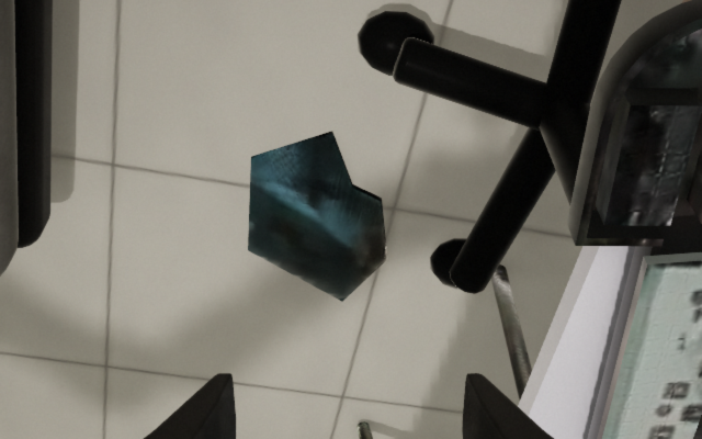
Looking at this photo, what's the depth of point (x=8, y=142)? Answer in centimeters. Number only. 67
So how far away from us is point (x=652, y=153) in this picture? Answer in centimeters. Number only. 29
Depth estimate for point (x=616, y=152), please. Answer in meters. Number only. 0.30
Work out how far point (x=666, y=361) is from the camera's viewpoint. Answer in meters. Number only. 0.33
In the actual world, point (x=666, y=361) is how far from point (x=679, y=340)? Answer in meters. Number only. 0.01
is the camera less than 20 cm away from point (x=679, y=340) Nope
